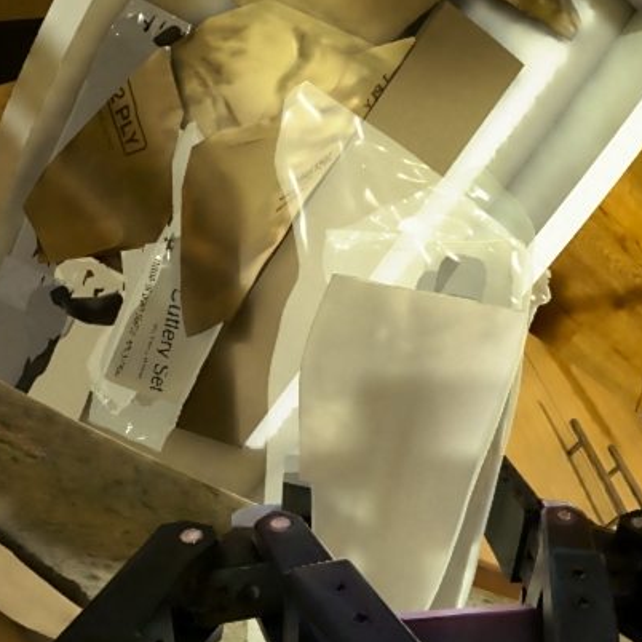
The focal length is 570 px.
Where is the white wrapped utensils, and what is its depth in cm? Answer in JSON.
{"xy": [411, 299], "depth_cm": 11.4}
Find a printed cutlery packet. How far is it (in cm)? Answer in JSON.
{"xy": [152, 401], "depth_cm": 31.9}
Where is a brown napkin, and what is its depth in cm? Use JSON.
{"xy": [128, 179], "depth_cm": 26.1}
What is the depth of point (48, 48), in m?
0.197
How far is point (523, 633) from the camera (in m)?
0.084
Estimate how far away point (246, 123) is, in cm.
24.7
